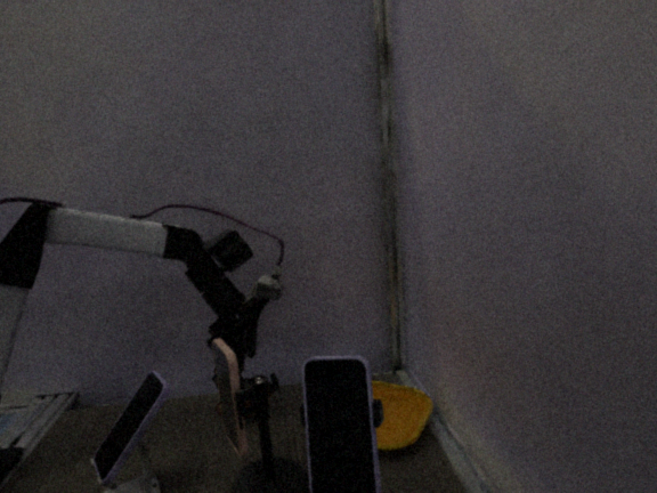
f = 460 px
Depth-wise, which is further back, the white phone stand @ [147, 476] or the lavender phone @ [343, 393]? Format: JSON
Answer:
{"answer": "white phone stand"}
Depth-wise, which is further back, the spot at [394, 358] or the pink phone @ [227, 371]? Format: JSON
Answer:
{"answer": "spot at [394, 358]"}
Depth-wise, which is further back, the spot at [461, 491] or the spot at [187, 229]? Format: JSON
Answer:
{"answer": "spot at [187, 229]"}
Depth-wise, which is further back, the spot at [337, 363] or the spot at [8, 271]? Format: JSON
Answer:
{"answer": "spot at [8, 271]"}
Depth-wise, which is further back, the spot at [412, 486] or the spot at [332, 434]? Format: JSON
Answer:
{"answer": "spot at [412, 486]"}
